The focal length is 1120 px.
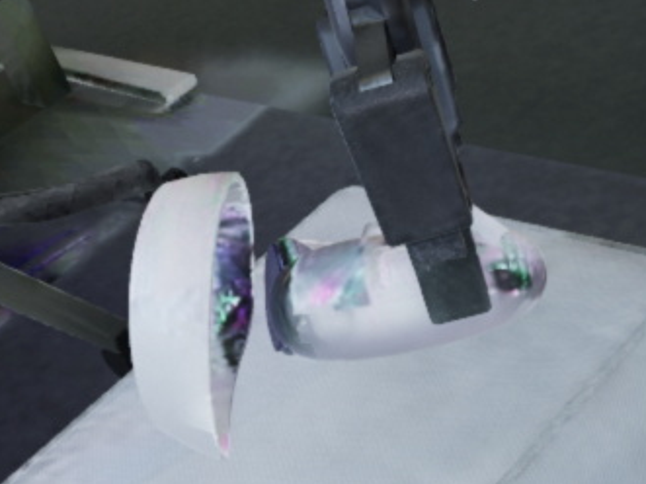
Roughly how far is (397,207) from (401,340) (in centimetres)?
7.7

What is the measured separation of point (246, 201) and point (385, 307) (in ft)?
0.233

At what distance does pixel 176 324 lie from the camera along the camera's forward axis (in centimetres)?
34.9

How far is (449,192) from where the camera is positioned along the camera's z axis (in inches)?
12.79

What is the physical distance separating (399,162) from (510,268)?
0.279 feet

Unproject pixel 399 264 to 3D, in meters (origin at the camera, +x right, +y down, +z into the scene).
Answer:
(0.026, 0.008, 0.387)

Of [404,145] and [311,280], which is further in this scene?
[311,280]

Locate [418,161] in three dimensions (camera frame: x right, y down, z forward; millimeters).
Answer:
(27, -23, 317)

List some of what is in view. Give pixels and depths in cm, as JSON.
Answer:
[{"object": "white ring", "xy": [194, 381], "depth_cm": 35.0}]

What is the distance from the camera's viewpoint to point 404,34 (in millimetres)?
324

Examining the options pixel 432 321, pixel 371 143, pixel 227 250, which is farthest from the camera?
pixel 227 250

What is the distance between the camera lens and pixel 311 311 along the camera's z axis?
1.285 ft

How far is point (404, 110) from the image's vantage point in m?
0.305

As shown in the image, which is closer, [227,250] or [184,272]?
[184,272]

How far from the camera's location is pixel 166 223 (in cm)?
36.3

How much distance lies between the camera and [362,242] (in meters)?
0.399

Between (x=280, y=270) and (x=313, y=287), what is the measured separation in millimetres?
21

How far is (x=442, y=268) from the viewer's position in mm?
370
